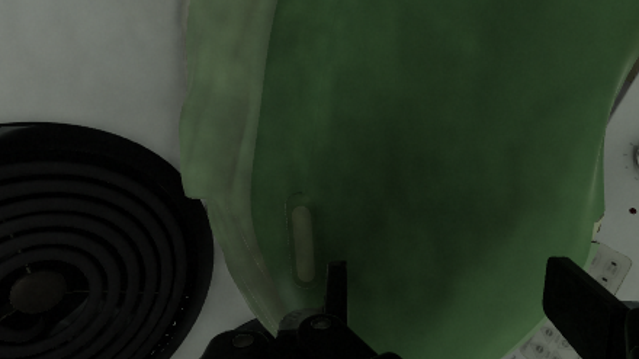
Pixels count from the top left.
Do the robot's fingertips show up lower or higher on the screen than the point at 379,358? Higher.
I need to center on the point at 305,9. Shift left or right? Left.
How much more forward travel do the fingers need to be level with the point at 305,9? 0.005 metres.
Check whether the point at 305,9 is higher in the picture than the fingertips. Yes.
